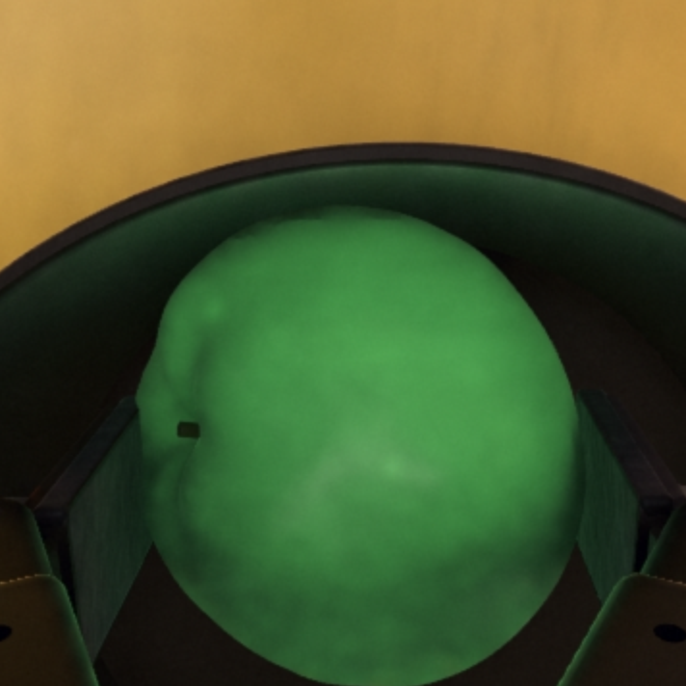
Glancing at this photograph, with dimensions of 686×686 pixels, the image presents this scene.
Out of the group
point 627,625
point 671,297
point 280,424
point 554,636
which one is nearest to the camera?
point 627,625

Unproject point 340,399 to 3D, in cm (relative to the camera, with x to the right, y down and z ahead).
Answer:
(0.0, 0.7, 10.8)

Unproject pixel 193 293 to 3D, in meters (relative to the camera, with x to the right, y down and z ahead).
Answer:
(-0.020, -0.007, 0.125)

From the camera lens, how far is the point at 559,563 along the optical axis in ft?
0.403

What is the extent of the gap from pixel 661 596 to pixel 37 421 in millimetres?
120

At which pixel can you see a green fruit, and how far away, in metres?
[303, 500], 0.107 metres

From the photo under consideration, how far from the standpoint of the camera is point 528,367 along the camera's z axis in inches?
4.65

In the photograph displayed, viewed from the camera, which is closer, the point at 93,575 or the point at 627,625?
the point at 627,625

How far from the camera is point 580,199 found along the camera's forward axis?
4.75 inches

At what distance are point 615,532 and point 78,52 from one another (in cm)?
12.6

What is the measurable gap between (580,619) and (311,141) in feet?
0.356

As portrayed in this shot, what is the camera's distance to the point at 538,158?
106 millimetres

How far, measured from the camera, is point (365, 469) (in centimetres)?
10.7

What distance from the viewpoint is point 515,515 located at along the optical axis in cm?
11.2

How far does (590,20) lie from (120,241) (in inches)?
3.74

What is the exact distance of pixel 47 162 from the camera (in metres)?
0.176

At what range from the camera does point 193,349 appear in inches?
4.79

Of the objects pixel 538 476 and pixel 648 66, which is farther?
pixel 648 66
